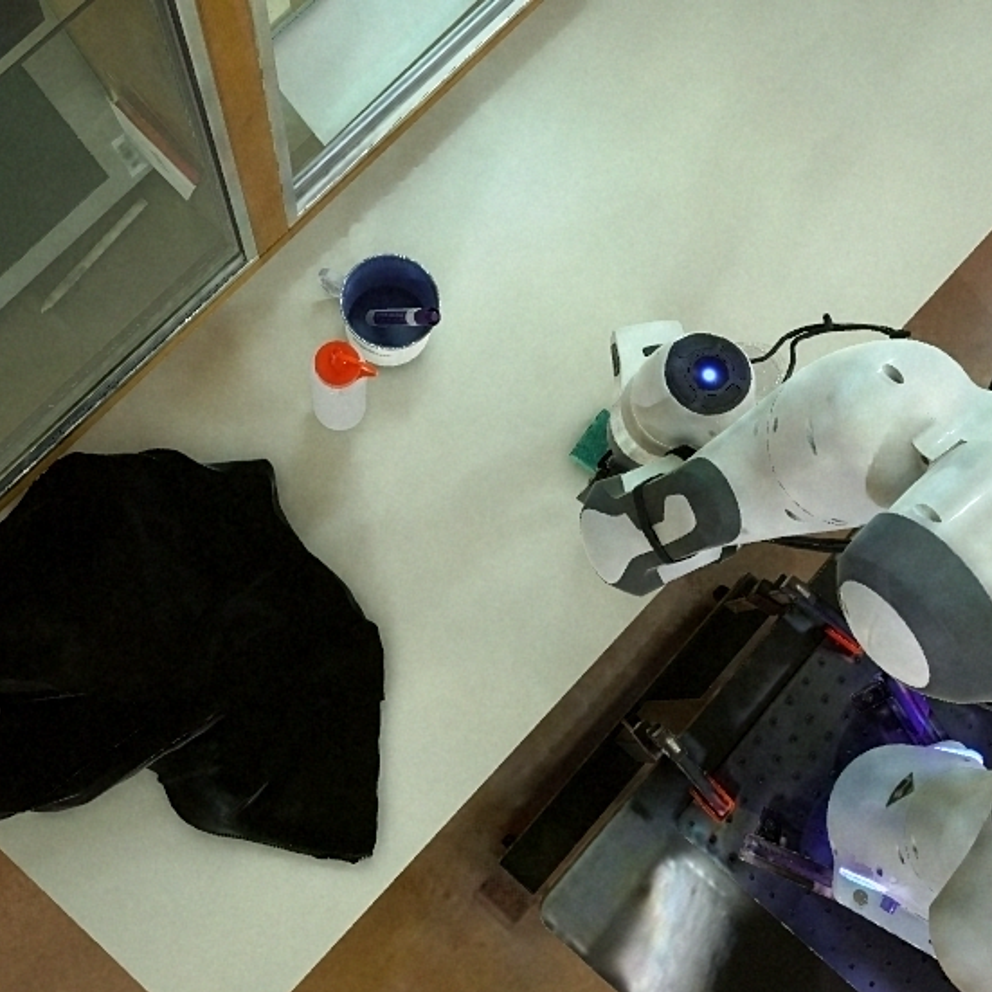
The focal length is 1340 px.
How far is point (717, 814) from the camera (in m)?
1.265
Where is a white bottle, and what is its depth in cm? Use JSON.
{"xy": [350, 402], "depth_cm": 124.7}
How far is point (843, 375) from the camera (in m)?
0.759
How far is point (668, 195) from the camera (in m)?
1.444
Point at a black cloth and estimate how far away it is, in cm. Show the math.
Location: (213, 589)
Opposite edges: (160, 783), (190, 457)
Size in pixels = √((190 − 160)² + (783 − 457)²) = 327 px
True size ≈ 31.5 cm
Depth = focal length × true size / size in pixels = 1340 × 31.5 / 327 = 129.1 cm
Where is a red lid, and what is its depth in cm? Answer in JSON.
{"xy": [339, 368], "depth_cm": 119.4}
